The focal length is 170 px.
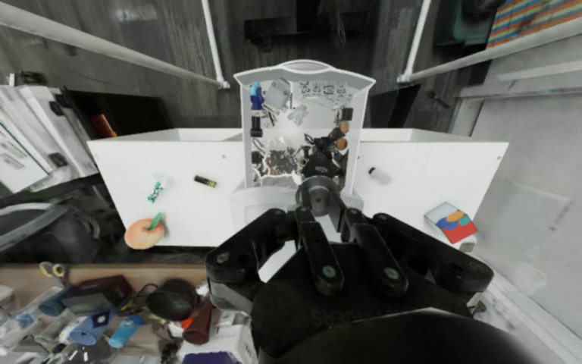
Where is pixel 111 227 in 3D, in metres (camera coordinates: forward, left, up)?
(1.254, 1.309, -0.329)

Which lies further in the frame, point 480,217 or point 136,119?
point 480,217

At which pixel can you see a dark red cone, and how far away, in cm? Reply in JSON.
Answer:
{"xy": [195, 329], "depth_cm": 55.3}

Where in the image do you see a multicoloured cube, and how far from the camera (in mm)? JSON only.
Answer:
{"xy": [451, 225], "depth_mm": 371}

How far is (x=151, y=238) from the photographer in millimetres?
414

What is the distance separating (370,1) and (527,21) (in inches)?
25.20

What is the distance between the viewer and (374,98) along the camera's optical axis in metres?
1.014

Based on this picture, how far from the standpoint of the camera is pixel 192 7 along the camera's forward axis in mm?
941

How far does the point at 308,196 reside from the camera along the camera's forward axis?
150mm

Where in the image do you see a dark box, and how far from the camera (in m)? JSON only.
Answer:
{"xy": [87, 301], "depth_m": 0.613}

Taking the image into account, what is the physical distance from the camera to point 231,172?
402mm

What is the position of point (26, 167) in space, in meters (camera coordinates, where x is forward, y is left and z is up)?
(0.591, 0.911, 0.051)

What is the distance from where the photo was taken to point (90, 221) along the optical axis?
0.918 metres

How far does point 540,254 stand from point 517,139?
1.797ft

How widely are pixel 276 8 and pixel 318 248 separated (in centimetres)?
129.3

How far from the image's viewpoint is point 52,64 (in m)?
1.070

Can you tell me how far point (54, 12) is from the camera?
97.1 cm

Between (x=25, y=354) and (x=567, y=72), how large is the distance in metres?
2.773

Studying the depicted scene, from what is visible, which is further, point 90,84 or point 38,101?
point 90,84

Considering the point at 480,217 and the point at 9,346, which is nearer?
the point at 9,346
